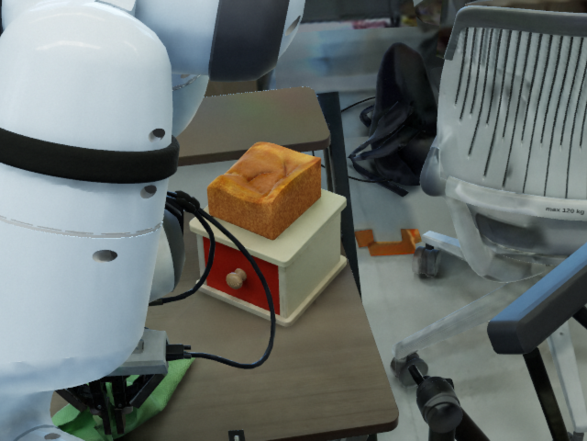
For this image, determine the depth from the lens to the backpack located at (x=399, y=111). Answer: 275 cm
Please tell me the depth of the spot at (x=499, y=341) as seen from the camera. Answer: 91 cm
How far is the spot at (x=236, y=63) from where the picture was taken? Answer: 65 cm
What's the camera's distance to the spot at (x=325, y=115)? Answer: 164 cm
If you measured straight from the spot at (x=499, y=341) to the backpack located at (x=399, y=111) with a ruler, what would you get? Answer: 187 cm
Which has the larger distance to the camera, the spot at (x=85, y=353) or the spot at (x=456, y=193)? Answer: The spot at (x=456, y=193)
